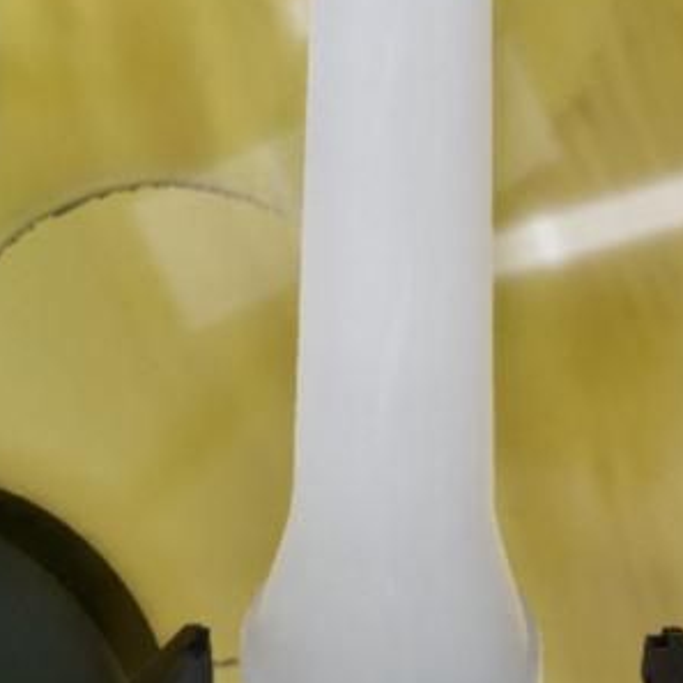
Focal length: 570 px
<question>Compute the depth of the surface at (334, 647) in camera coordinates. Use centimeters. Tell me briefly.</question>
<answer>The distance between the lens and the surface at (334, 647) is 9.6 centimeters.</answer>
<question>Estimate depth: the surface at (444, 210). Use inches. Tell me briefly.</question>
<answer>Relative to the camera, the surface at (444, 210) sits at a depth of 3.1 inches.</answer>
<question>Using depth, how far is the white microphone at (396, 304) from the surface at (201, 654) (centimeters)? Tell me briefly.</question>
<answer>The distance from the white microphone at (396, 304) to the surface at (201, 654) is 6.4 centimeters.</answer>
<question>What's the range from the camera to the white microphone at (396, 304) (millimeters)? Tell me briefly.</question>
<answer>Measured from the camera, the white microphone at (396, 304) is 82 millimeters away.</answer>
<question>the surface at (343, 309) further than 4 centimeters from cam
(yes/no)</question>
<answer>yes</answer>
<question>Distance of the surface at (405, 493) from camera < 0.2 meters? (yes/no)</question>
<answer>yes</answer>
